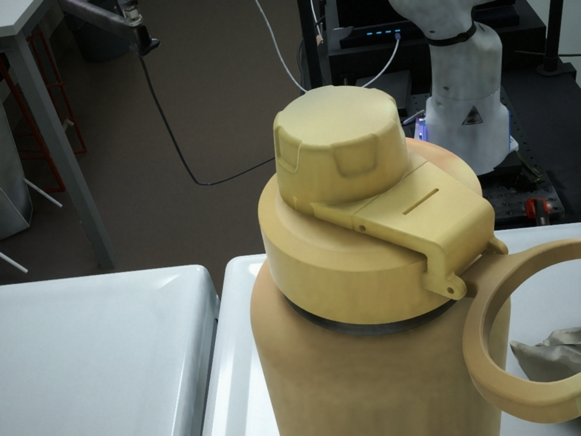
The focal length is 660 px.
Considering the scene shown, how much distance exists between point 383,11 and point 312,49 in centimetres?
28.0

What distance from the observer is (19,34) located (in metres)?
1.85

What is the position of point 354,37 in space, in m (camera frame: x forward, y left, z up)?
(1.489, -0.145, 0.404)

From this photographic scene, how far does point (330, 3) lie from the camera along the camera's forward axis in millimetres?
1738

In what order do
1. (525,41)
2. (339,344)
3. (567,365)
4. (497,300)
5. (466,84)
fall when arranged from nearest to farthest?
(497,300) → (339,344) → (567,365) → (466,84) → (525,41)

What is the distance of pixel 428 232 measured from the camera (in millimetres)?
177

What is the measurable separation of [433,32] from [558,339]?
2.233 feet

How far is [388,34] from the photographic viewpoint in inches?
58.39

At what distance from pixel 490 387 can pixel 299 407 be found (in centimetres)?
8.4

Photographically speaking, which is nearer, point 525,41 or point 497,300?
point 497,300

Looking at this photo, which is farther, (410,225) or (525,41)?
(525,41)

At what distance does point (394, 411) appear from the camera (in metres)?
0.20

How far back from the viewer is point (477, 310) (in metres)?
0.17

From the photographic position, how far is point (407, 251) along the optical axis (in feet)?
0.60

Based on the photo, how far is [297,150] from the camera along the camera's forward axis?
0.19 meters

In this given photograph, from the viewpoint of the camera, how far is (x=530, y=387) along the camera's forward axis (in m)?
0.14

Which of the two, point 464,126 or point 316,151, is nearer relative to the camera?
point 316,151

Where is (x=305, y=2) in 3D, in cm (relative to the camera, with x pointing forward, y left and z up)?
(123.7, -2.8, 40.1)

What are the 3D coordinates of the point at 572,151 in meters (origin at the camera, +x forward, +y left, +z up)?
(1.234, -0.524, 0.123)

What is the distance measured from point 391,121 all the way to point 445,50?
35.36 inches

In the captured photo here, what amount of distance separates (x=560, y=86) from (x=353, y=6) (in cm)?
47.8

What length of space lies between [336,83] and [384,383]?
4.531 feet

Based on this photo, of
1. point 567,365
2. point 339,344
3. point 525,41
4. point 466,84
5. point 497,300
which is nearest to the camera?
point 497,300
